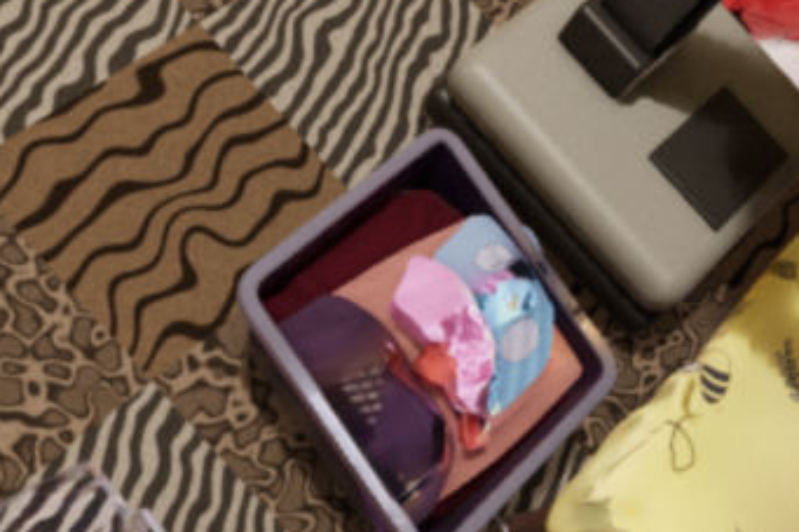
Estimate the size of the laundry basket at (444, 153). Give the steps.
Physical span ≈ 41.0 cm
Opposite edges: (325, 208), (522, 485)
Span in pixels = sqrt((522 - 325)^2 + (485 - 208)^2) = 340 px
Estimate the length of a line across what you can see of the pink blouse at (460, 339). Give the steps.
Physical span ≈ 16.3 cm
Opposite edges: (405, 273), (491, 376)
Span in pixels = sqrt((491 - 405)^2 + (376 - 273)^2) = 134 px
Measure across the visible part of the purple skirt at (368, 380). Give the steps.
Physical span ≈ 27.2 cm
Opposite edges: (313, 300), (443, 487)
Span in pixels = sqrt((443 - 313)^2 + (487 - 300)^2) = 228 px
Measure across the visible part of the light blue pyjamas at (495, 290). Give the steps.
Physical span ≈ 22.9 cm
Opposite edges: (470, 218), (529, 384)
Span in pixels = sqrt((529 - 470)^2 + (384 - 218)^2) = 176 px
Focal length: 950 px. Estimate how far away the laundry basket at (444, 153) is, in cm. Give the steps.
Depth = focal length * physical span / span in pixels = 950 * 41.0 / 340 = 114.6 cm
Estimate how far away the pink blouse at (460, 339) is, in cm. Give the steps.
Depth = focal length * physical span / span in pixels = 950 * 16.3 / 134 = 115.6 cm
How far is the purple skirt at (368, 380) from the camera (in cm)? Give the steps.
Depth = focal length * physical span / span in pixels = 950 * 27.2 / 228 = 113.3 cm
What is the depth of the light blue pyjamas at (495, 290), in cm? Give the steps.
Depth = focal length * physical span / span in pixels = 950 * 22.9 / 176 = 123.6 cm
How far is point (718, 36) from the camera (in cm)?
149.4
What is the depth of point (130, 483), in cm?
121.9
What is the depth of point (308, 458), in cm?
130.0
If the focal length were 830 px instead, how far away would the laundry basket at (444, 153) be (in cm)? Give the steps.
Depth = focal length * physical span / span in pixels = 830 * 41.0 / 340 = 100.1 cm
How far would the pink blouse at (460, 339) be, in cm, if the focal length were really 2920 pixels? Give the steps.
Depth = focal length * physical span / span in pixels = 2920 * 16.3 / 134 = 355.2 cm
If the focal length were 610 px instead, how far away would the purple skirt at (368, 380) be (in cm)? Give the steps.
Depth = focal length * physical span / span in pixels = 610 * 27.2 / 228 = 72.8 cm
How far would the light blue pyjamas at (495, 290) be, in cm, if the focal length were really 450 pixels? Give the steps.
Depth = focal length * physical span / span in pixels = 450 * 22.9 / 176 = 58.6 cm
